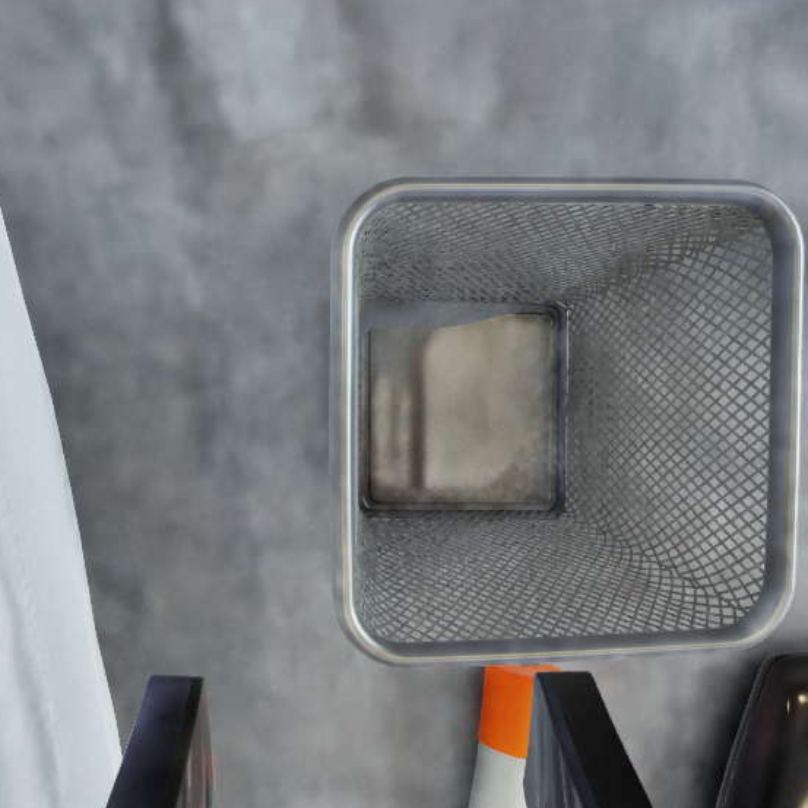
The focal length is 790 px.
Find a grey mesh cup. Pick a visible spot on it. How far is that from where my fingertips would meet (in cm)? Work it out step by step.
Where the fingertips would meet: at (371, 721), depth ≈ 10.5 cm
Grey mesh cup: at (409, 405), depth ≈ 26.0 cm
Ahead = object depth − fingertip depth = 26.0 − 10.5 = 15.5 cm
Right of the fingertips ≈ 1.9 cm
Down from the fingertips ≈ -4.2 cm
Distance = √(ahead² + right² + down²) = √(15.5² + 1.9² + (-4.2)²) = 16.2 cm
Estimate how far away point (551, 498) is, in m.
0.27
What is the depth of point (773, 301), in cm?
16.8
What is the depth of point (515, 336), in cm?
26.1
